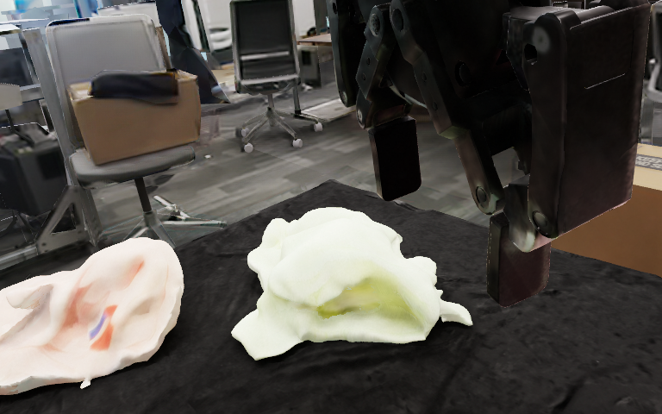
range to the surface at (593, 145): 130 mm
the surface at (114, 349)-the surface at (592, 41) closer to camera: The surface at (592, 41)
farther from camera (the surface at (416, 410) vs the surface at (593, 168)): The surface at (416, 410)
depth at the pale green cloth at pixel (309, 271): 442 mm
